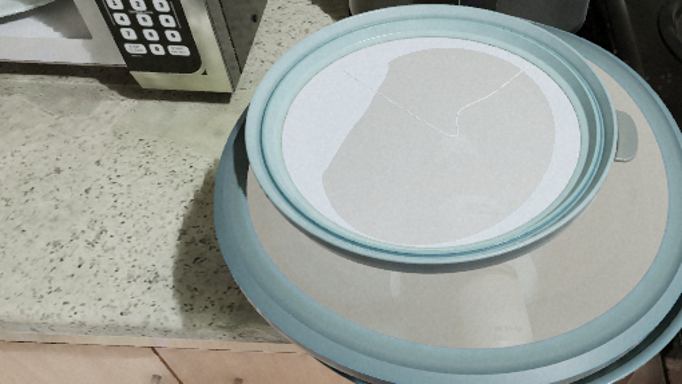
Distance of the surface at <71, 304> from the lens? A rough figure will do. 20 inches
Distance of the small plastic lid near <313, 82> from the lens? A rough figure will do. 16 inches
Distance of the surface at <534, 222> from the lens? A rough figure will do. 13 inches
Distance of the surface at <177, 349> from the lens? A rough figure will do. 23 inches
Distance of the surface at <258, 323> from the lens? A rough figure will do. 19 inches
